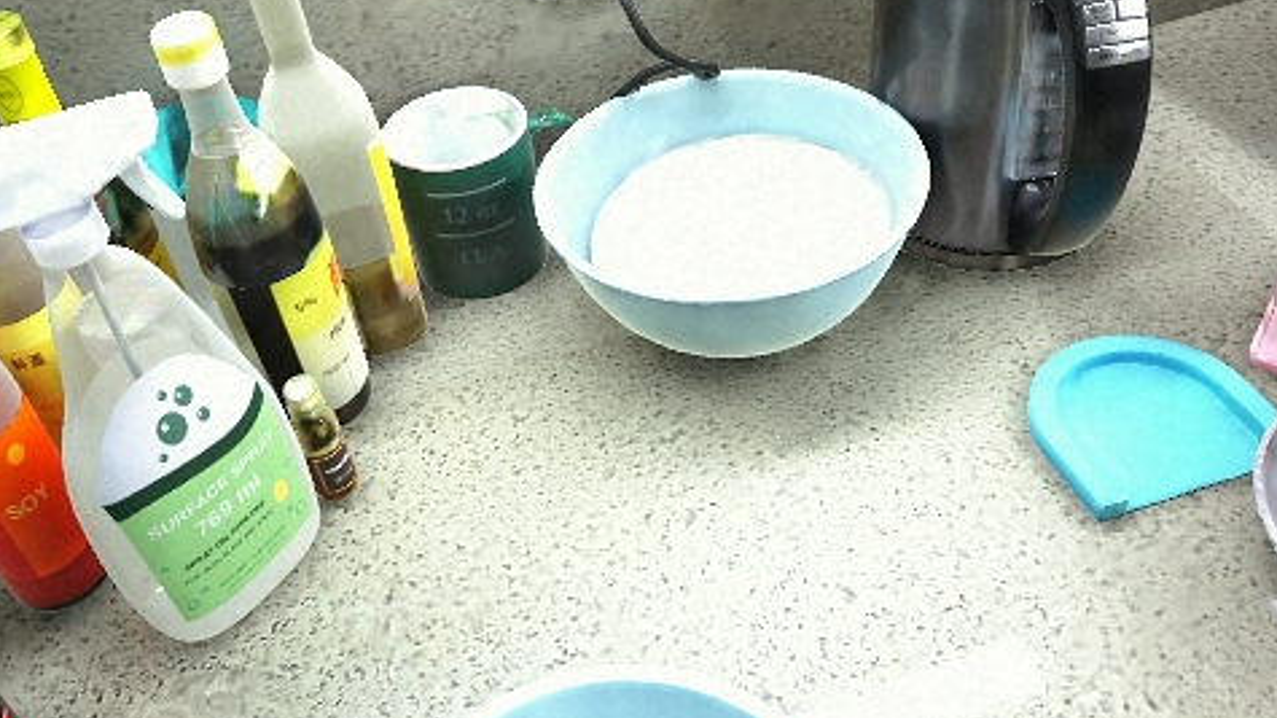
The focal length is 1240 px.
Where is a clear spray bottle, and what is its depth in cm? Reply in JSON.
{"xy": [157, 380], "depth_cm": 54.9}
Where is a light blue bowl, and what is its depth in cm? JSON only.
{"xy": [560, 211], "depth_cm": 73.0}
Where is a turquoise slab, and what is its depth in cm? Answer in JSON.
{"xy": [1119, 434], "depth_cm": 64.1}
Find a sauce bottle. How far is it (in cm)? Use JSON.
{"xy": [12, 512], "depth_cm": 59.9}
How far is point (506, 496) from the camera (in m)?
0.672
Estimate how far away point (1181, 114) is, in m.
0.837
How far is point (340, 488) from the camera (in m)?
0.677
